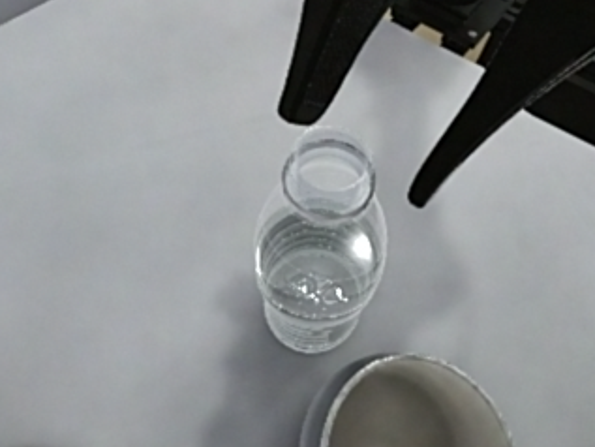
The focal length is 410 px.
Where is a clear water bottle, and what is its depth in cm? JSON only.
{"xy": [321, 200], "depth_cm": 11.9}
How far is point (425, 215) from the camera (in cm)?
31.4
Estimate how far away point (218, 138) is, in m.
0.339
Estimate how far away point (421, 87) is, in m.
0.384
